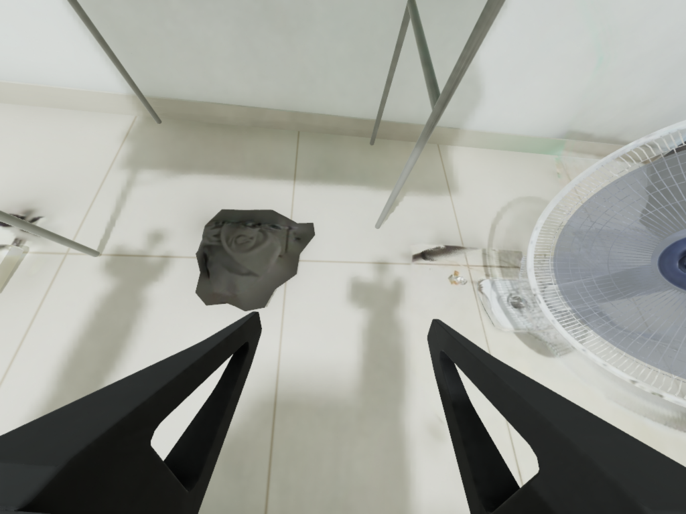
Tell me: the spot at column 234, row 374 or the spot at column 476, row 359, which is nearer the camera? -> The spot at column 476, row 359
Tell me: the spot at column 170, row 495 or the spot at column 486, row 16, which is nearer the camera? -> The spot at column 170, row 495
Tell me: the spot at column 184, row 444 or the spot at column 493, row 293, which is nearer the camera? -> The spot at column 184, row 444
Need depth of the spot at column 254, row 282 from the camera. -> Approx. 605 mm
